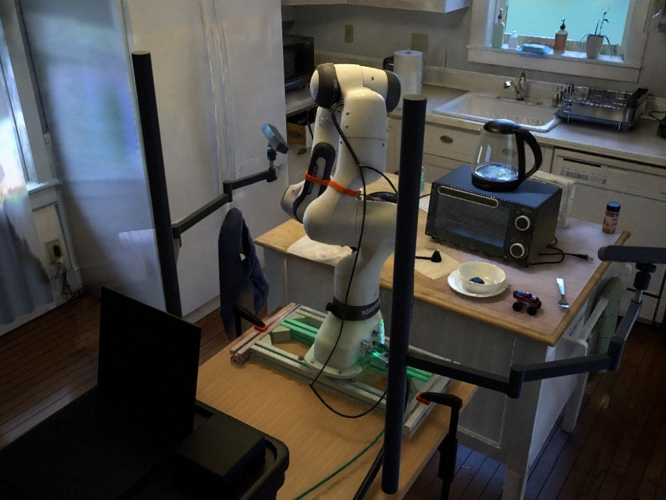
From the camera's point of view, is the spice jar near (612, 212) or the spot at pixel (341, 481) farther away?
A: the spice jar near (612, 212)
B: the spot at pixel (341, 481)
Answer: A
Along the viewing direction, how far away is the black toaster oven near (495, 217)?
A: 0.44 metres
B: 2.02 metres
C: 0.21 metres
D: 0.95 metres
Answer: B
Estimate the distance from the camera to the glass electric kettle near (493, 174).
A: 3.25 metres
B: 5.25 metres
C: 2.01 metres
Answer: C
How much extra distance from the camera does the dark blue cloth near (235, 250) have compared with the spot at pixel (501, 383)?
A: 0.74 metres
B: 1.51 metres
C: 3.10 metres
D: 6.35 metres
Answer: A
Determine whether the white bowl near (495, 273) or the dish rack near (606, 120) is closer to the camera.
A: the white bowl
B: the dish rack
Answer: A
